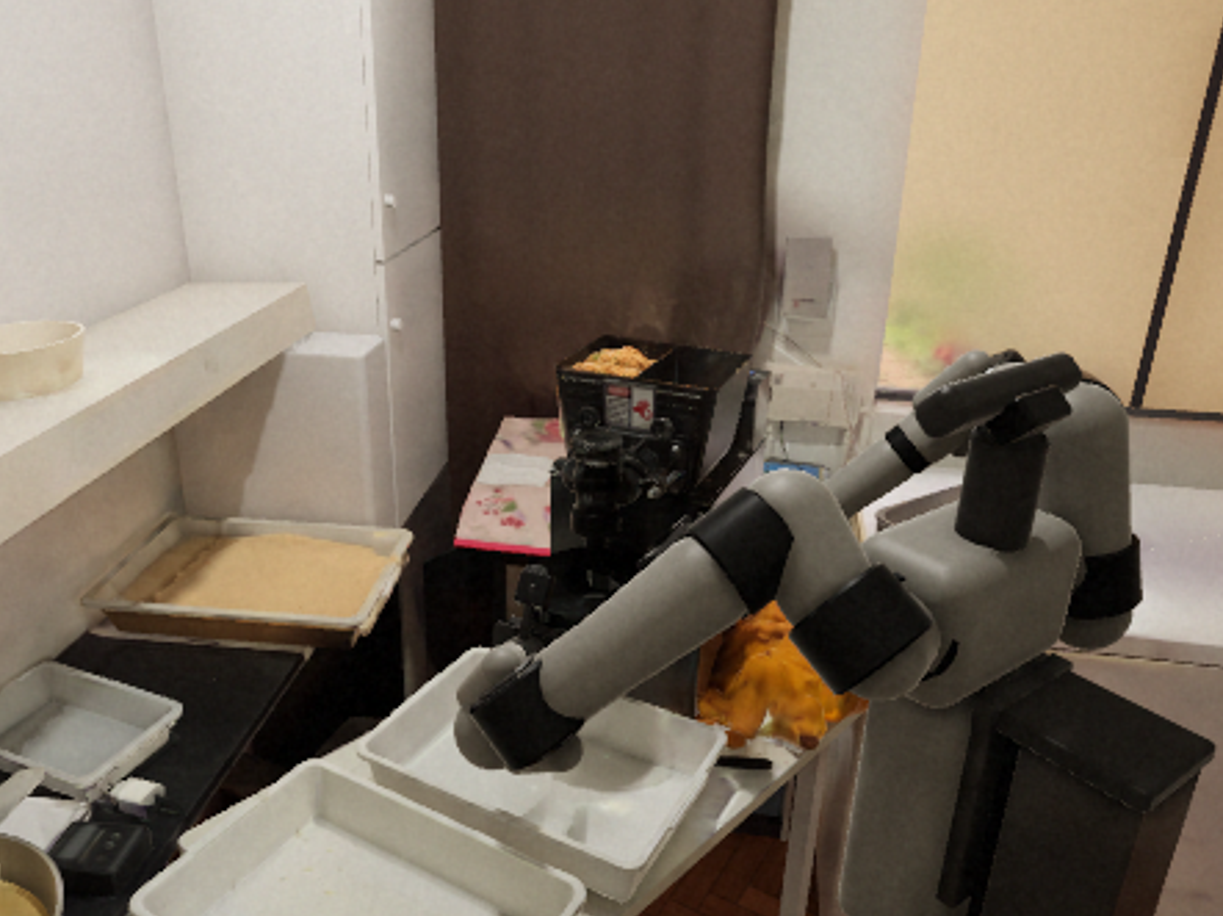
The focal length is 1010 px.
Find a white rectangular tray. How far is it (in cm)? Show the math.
Pixel: (327, 637)
Endpoints: (113, 569), (392, 590)
Size in pixels = √((392 − 113)² + (590 − 569)²) = 280 px
True size ≈ 52.7 cm
Distance from the camera = focal length × true size ÷ size in pixels = 1010 × 52.7 ÷ 280 = 190.1 cm
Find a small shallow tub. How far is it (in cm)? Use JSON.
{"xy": [42, 704], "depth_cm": 161.7}
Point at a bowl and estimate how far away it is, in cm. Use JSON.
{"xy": [15, 347], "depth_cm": 151.0}
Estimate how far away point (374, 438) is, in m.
2.032
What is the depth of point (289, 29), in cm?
186.5
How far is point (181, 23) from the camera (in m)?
1.893
